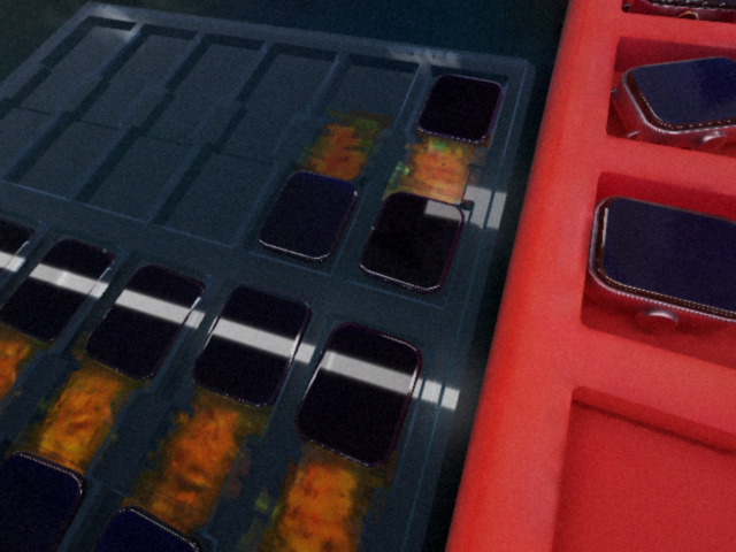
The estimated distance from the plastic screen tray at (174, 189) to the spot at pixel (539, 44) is eight inches.
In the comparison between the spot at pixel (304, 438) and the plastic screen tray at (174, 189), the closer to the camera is the spot at pixel (304, 438).
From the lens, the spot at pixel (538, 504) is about three inches away.
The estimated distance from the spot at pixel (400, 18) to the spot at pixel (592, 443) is nine inches.
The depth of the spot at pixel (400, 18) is eight inches.
